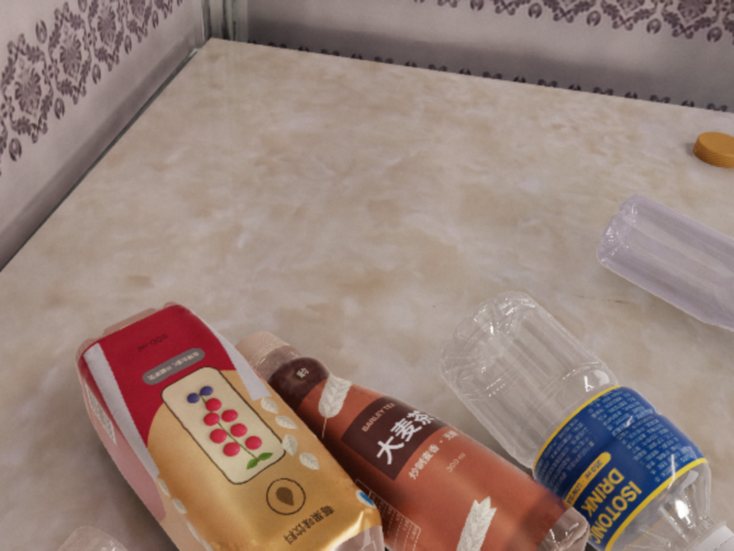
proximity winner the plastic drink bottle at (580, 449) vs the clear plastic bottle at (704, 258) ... plastic drink bottle
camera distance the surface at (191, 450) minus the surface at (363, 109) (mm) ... -359
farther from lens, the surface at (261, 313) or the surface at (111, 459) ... surface at (261, 313)
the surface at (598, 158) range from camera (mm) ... 606
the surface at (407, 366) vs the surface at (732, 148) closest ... surface at (407, 366)
